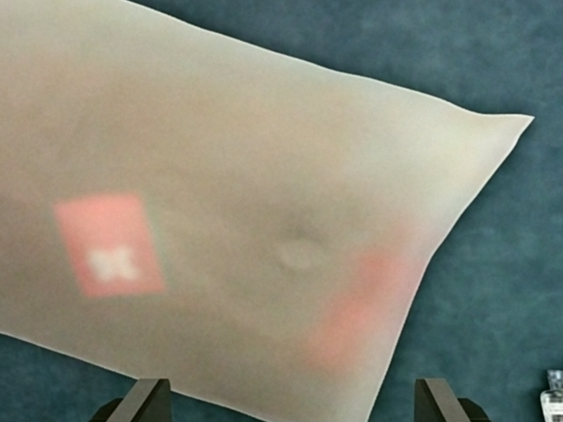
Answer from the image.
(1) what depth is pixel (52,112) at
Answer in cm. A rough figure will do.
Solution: It's roughly 33 cm from the lens.
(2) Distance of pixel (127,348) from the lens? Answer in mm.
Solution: Maybe 345 mm.
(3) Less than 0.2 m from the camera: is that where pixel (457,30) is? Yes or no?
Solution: no
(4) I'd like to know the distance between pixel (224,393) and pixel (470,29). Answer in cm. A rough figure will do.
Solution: It's about 27 cm.
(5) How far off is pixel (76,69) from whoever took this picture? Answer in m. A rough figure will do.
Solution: It's about 0.33 m away.
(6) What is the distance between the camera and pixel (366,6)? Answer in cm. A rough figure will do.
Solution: 35 cm or so.
